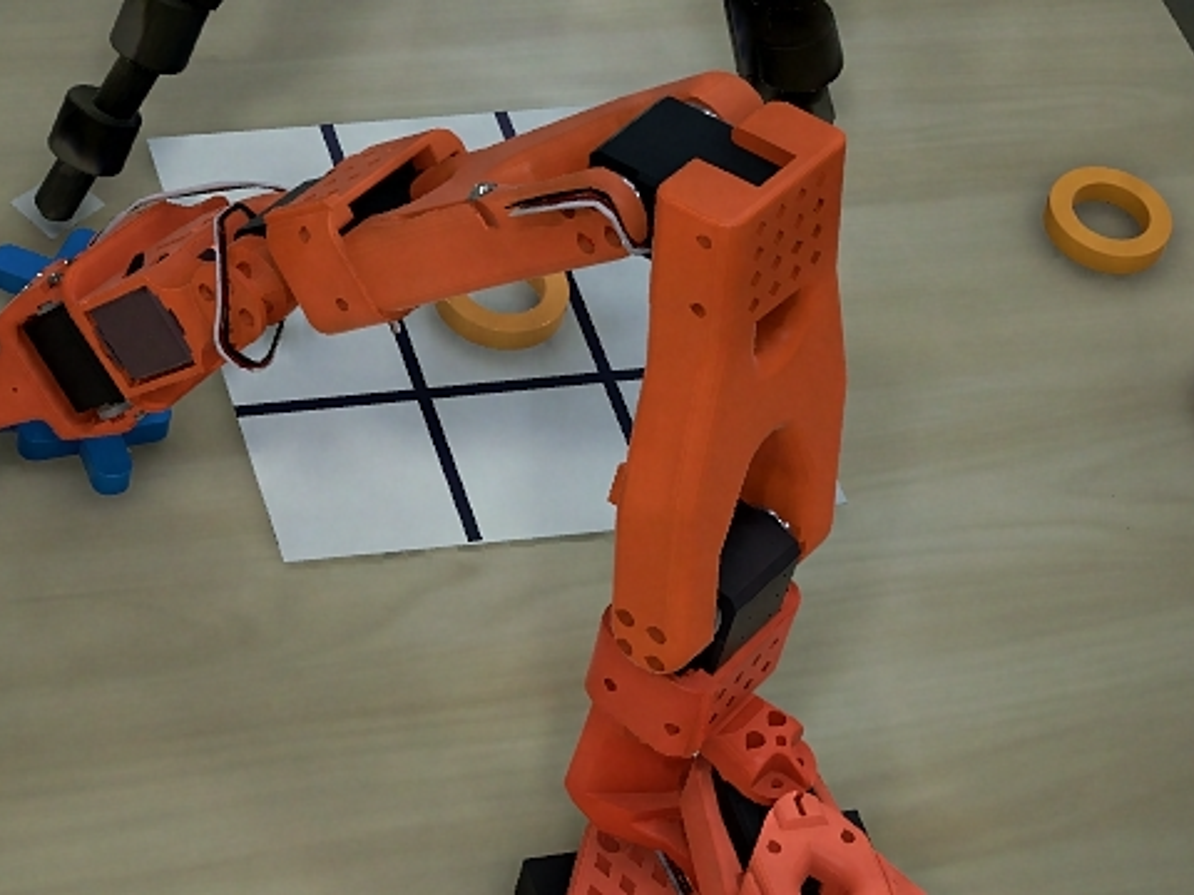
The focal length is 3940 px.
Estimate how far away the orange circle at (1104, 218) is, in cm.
130.3
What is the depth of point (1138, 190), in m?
1.324
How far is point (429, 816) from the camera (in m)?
1.106
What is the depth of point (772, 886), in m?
1.003
